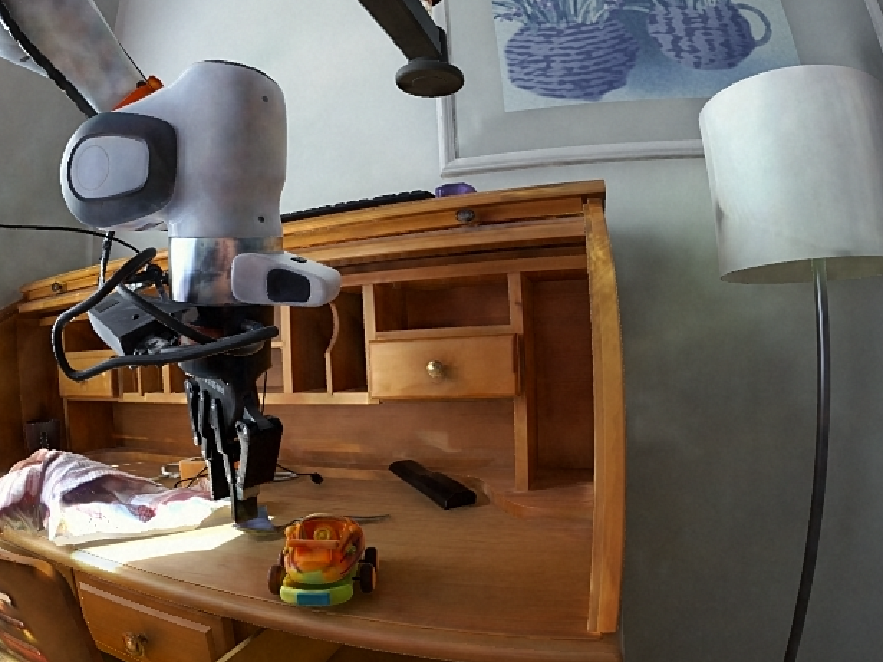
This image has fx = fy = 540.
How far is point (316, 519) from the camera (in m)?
0.494
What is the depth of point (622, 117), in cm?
84.9
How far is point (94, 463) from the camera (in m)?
0.635
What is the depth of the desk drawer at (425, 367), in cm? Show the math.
Real size ≈ 21.2 cm
Edges: (369, 370), (519, 364)
Size in the image = √((519 - 369)² + (370 - 364)²) = 150 px
Depth = focal length × real size / size in the image = 540 × 21.2 / 150 = 76.3 cm
